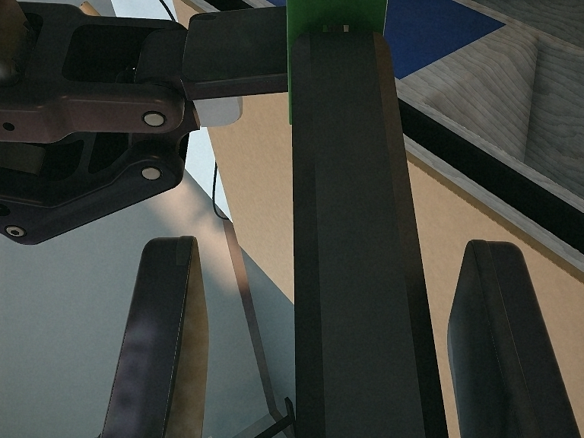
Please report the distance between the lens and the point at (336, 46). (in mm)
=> 107 mm
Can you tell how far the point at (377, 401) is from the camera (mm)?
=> 72 mm
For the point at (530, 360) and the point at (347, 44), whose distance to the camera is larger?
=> the point at (347, 44)
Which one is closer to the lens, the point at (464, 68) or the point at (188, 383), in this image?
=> the point at (188, 383)
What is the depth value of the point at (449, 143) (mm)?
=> 298 mm
